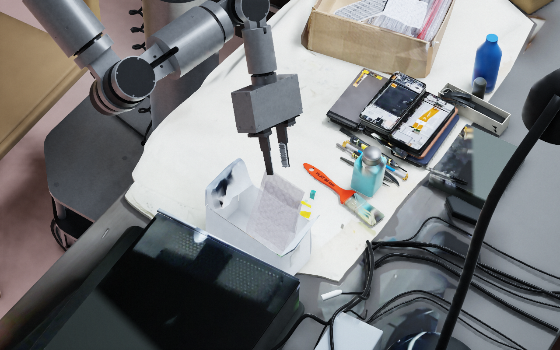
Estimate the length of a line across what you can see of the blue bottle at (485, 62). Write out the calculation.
Real size ≈ 5.1 cm
Endpoints: (474, 60), (499, 65)
Apparent size = sqrt((499 - 474)^2 + (65 - 60)^2) = 25 px
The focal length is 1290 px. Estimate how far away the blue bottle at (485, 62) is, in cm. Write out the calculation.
Distance from the camera = focal length * real size / apparent size = 1290 * 5.1 / 25 = 263.2 cm
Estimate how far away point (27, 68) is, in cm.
312.4
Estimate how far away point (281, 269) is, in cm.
233.5
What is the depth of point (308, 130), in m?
2.623
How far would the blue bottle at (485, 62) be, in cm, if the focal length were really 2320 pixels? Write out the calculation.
Distance from the camera = focal length * real size / apparent size = 2320 * 5.1 / 25 = 473.3 cm
